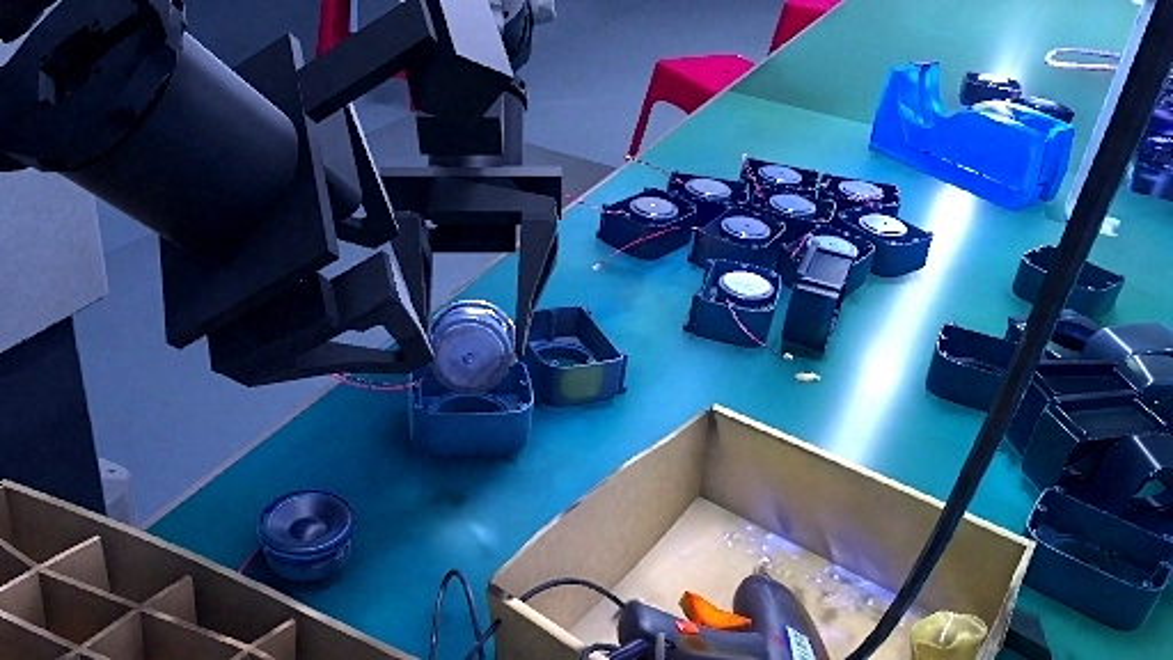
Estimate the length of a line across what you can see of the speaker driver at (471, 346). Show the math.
Real size: about 5.3 cm
Edge pixels: (468, 300), (475, 394)
Size in pixels = sqrt((475 - 468)^2 + (394 - 300)^2) = 94 px
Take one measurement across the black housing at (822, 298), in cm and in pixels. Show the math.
Real size: about 3.7 cm
Edge pixels: (792, 290), (840, 303)
Size in pixels = sqrt((840 - 792)^2 + (303 - 290)^2) = 50 px
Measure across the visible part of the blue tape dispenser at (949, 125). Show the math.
Real size: about 22.5 cm
Edge pixels: (879, 95), (1064, 176)
Size in pixels = sqrt((1064 - 879)^2 + (176 - 95)^2) = 202 px
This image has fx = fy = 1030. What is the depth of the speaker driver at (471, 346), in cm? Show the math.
Distance from the camera = focal length * real size / size in pixels = 1030 * 5.3 / 94 = 58.1 cm
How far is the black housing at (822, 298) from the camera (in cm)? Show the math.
Distance from the camera = focal length * real size / size in pixels = 1030 * 3.7 / 50 = 76.2 cm
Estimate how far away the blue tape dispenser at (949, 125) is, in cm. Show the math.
Distance from the camera = focal length * real size / size in pixels = 1030 * 22.5 / 202 = 114.7 cm
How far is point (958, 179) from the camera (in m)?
1.171
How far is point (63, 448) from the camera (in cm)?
87.8
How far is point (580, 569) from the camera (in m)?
0.546
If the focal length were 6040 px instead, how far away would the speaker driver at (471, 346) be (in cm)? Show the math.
Distance from the camera = focal length * real size / size in pixels = 6040 * 5.3 / 94 = 340.6 cm
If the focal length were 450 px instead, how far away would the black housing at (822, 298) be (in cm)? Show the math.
Distance from the camera = focal length * real size / size in pixels = 450 * 3.7 / 50 = 33.3 cm
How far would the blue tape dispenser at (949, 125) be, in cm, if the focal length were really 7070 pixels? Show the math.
Distance from the camera = focal length * real size / size in pixels = 7070 * 22.5 / 202 = 787.5 cm
